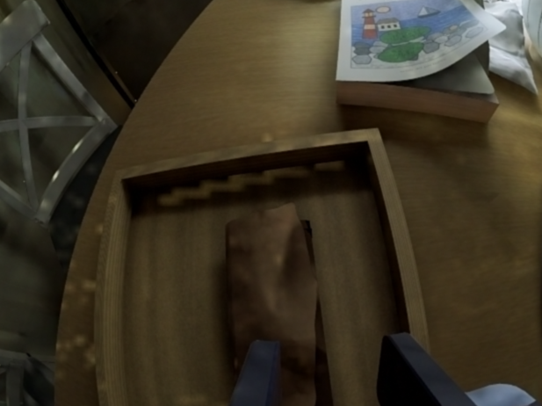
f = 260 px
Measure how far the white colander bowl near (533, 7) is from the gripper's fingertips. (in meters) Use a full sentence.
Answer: Measured at the fingertips, my distance to the white colander bowl near (533, 7) is 0.349m.
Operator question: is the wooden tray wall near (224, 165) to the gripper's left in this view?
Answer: Yes
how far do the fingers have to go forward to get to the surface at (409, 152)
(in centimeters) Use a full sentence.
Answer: Along the tool axis, the surface at (409, 152) sits beyond the tool tip by 9.8cm.
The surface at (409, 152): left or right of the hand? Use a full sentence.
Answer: For alignment with the surface at (409, 152), the direction of travel is right.
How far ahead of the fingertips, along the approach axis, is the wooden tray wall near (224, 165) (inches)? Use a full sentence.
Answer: Along the gripper's pointing direction, the wooden tray wall near (224, 165) lies ahead of the fingertips by 3.3in.
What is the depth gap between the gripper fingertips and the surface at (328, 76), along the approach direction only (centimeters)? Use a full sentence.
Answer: Along the tool axis, the surface at (328, 76) sits beyond the tool tip by 13.2cm.
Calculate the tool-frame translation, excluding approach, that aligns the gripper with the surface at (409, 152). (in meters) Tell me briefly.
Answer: The gripper should go 0.064m right and 0.080m up.
